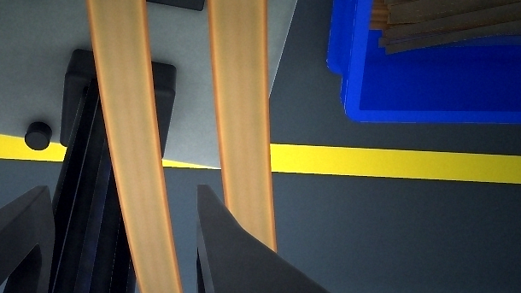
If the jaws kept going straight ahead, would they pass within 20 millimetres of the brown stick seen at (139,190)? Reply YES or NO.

NO

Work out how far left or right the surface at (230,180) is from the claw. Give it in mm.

29 right

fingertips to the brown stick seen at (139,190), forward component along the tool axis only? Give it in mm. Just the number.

76

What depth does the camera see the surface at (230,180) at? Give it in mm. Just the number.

246

